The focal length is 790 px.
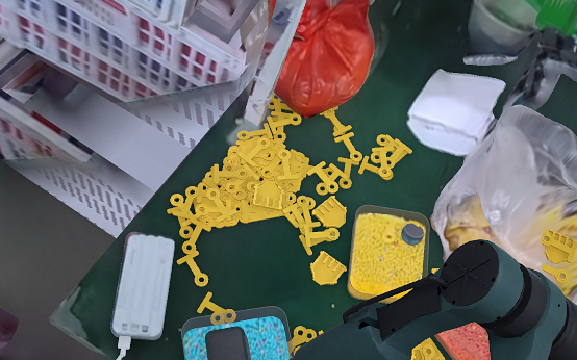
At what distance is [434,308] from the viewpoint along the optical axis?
0.607 m

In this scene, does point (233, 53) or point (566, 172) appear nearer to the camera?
point (566, 172)

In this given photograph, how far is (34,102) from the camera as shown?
2.055m

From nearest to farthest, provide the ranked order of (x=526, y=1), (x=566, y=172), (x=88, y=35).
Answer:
(x=566, y=172) < (x=526, y=1) < (x=88, y=35)

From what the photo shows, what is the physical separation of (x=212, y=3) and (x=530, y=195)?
0.649 meters

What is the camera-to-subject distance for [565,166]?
1.085 meters

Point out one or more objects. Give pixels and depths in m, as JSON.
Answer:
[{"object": "white folded packet", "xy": [448, 113], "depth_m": 1.320}, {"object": "white power bank", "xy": [155, 257], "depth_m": 1.124}, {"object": "clear cup", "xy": [497, 10], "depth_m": 1.381}]

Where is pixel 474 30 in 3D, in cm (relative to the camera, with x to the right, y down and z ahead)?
(33.1, -26.6, 139.9)

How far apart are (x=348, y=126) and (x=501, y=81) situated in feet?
0.888

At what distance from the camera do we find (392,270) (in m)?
1.165

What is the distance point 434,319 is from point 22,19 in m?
1.226

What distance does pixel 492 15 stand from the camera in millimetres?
1385

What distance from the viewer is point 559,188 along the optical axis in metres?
1.128

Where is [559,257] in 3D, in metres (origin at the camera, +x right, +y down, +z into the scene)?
(0.381, 0.109, 1.091)

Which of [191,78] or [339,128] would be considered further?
[191,78]

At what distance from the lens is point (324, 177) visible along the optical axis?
1.232 m

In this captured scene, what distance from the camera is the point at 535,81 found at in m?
1.337

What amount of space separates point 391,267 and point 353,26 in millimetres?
390
